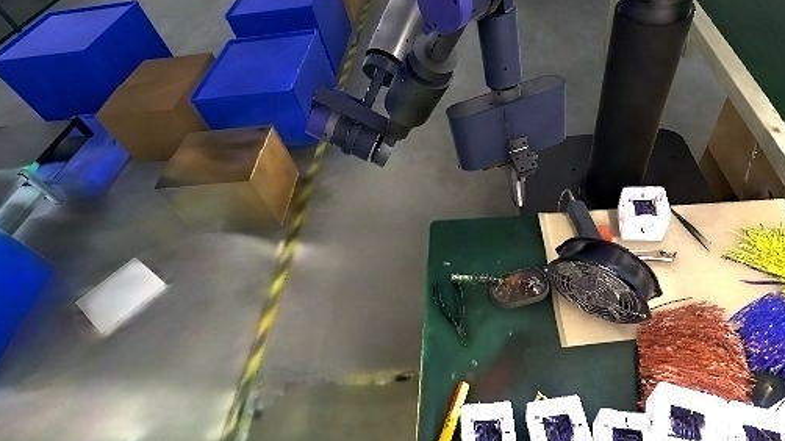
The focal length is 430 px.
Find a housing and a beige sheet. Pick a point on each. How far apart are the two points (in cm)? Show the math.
Housing: at (487, 429), depth ≈ 62.7 cm
Beige sheet: at (682, 280), depth ≈ 79.3 cm
Gap across the image ≈ 42.3 cm
Depth gap = 79.3 − 62.7 = 16.6 cm
Distance = √(gap across the image² + depth gap²) = √(42.3² + 16.6²) = 45.4 cm
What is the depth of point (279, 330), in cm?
168.1
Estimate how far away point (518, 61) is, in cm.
52.1
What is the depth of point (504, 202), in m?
1.938
